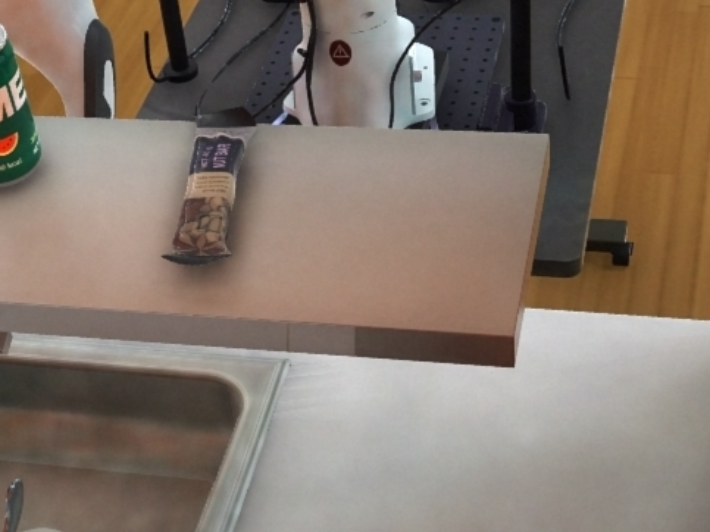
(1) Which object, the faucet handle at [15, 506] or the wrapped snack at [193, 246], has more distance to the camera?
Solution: faucet handle
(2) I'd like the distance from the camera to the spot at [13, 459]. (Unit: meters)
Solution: 1.77
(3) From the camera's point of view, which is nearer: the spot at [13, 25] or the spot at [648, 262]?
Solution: spot at [13, 25]
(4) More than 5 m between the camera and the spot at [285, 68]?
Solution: no
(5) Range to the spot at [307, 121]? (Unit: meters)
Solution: 1.92
